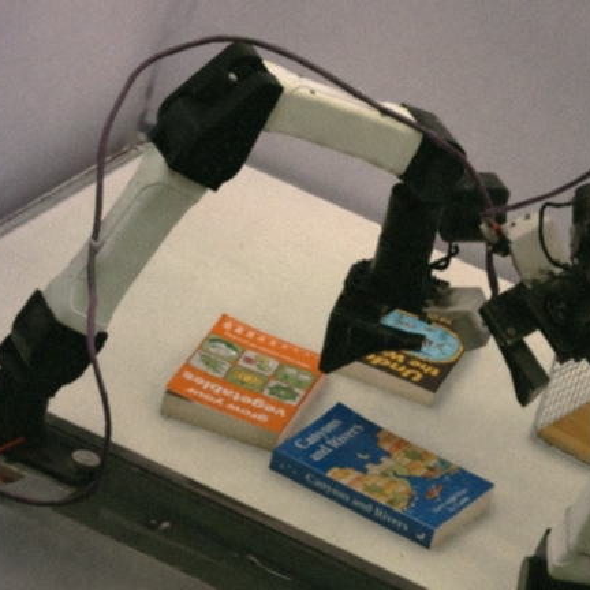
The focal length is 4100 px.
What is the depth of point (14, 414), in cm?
410.7
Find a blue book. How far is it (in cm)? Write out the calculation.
Pixel: (316, 458)
Edge pixels: (299, 433), (470, 520)
Apparent span = √((470 - 299)² + (520 - 433)²) = 192 px
Actual span ≈ 20.2 cm
Depth = focal length · actual span / apparent span = 4100 · 20.2 / 192 = 431.4 cm
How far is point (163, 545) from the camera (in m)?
4.044
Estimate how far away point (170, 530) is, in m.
4.074
